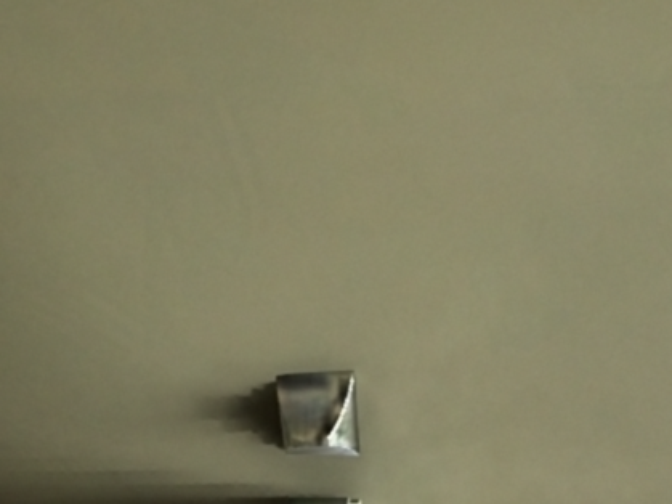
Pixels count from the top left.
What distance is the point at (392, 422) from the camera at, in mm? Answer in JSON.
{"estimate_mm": 131}
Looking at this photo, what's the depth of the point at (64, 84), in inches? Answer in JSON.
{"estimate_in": 4.7}
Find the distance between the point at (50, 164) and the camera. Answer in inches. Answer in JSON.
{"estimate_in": 4.8}
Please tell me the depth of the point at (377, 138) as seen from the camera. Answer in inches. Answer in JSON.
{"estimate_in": 4.6}
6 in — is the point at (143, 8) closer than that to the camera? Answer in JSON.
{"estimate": true}
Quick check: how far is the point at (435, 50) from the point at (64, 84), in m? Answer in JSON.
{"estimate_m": 0.054}
